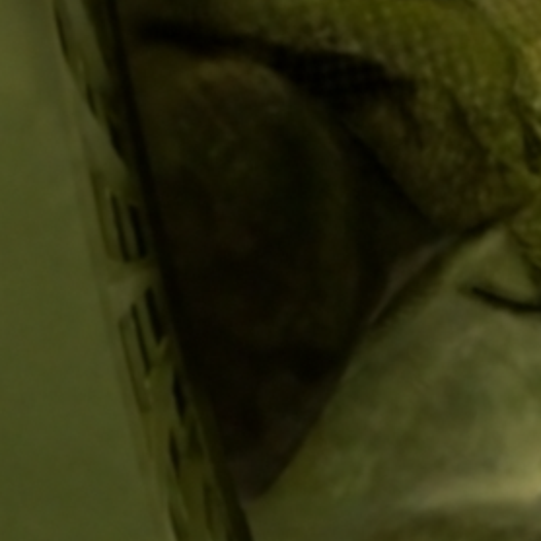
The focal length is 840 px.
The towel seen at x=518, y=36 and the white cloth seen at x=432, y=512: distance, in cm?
20.7 cm.

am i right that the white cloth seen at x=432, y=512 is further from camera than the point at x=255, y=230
Yes.

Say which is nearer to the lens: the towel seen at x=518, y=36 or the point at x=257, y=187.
The point at x=257, y=187.

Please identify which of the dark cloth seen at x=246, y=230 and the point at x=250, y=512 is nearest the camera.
The dark cloth seen at x=246, y=230.

